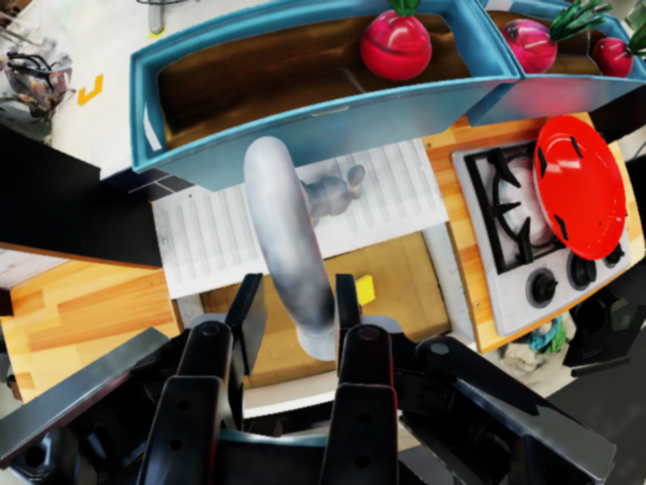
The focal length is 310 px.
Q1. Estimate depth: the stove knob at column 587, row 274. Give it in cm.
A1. 27.7

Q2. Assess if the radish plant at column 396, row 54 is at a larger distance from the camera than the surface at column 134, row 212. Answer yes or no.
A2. No

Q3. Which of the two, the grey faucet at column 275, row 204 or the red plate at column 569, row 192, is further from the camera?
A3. red plate

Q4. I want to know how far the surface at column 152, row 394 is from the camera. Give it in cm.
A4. 6.9

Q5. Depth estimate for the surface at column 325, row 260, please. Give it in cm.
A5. 41.2

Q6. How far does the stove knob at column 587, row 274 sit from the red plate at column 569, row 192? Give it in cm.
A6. 10.5

